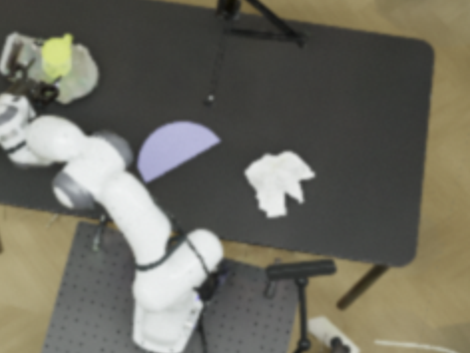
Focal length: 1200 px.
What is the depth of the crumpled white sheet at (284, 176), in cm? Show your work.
Real size ≈ 17.5 cm
Edges: (257, 197), (304, 162)
Apparent size = √((304 - 257)² + (197 - 162)²) = 59 px
Distance from the camera = focal length · real size / apparent size = 1200 · 17.5 / 59 = 355.9 cm
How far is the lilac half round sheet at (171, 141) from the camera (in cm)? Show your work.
Real size ≈ 11.9 cm
Edges: (163, 126), (183, 161)
Apparent size = √((183 - 163)² + (161 - 126)²) = 40 px
Distance from the camera = focal length · real size / apparent size = 1200 · 11.9 / 40 = 357.0 cm
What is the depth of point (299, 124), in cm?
350.0
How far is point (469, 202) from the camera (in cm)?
419.3
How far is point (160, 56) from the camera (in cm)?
356.1
